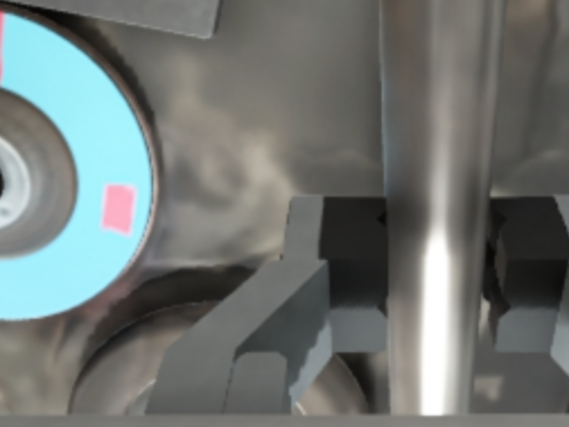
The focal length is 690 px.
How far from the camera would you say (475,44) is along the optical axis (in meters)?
0.087

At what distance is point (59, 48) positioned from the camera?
17.4 centimetres

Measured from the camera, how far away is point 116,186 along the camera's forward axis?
18.5 centimetres

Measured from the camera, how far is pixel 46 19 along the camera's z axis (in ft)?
0.574

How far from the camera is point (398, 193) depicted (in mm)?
99

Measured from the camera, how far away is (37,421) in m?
0.066

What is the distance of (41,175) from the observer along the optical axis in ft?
0.601

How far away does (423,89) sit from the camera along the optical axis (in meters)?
0.090

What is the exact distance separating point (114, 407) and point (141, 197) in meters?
0.062

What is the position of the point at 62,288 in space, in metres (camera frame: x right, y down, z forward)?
(-0.059, 0.019, 0.198)

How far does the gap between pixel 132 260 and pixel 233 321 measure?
0.383ft

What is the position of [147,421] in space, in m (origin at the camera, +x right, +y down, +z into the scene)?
(-0.012, 0.018, 0.065)
